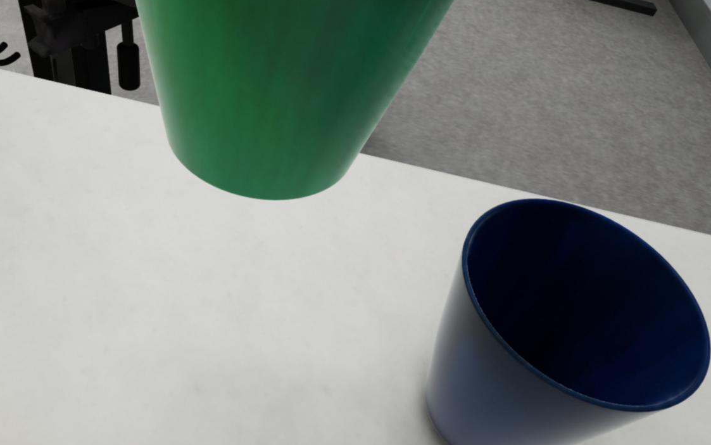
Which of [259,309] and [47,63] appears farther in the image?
[47,63]

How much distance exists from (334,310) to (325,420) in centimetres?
5.1

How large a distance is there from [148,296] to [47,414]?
0.189ft

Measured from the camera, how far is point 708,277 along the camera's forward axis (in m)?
0.329

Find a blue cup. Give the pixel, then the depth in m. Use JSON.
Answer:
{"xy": [565, 366], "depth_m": 0.239}

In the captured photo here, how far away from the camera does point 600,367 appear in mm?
223

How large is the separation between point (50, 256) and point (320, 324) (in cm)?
11.7

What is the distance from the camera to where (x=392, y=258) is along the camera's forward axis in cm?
28.7

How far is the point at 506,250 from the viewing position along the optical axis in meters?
0.224

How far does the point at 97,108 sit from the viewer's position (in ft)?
1.023

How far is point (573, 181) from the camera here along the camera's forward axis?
6.044 feet

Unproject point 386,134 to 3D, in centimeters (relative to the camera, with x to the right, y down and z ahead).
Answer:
(9.4, -26.9, 179.9)

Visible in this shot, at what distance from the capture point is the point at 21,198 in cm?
26.1

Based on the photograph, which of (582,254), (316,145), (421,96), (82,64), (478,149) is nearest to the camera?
(316,145)

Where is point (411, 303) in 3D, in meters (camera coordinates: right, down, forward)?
(0.026, 0.037, 0.271)

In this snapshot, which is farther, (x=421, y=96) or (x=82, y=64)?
(x=421, y=96)

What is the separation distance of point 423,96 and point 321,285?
179.5cm

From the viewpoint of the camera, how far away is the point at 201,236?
269mm
